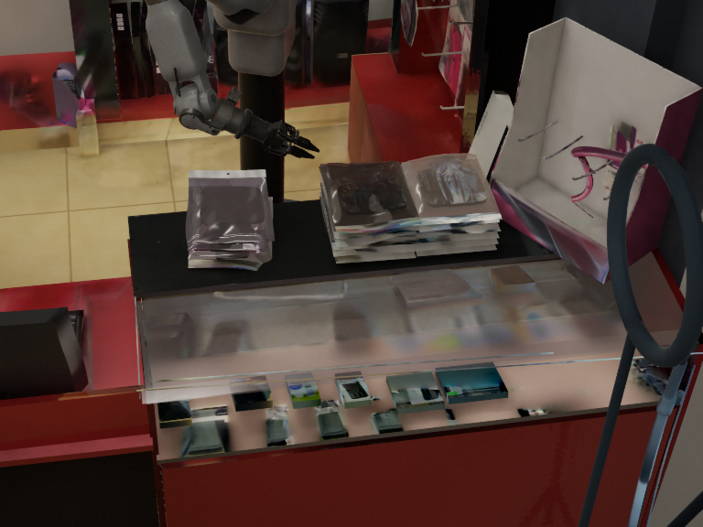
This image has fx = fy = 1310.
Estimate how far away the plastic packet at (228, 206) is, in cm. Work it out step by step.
Actual size: about 18.5 cm
Edges: (188, 207), (270, 206)
Size in the image = sqrt((270 - 188)^2 + (207 - 206)^2) = 82 px
Depth = focal length * actual size / size in the image = 1310 * 18.5 / 82 = 295.5 cm
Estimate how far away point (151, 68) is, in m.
4.90
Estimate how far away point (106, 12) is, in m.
4.56
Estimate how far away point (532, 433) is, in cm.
293.8
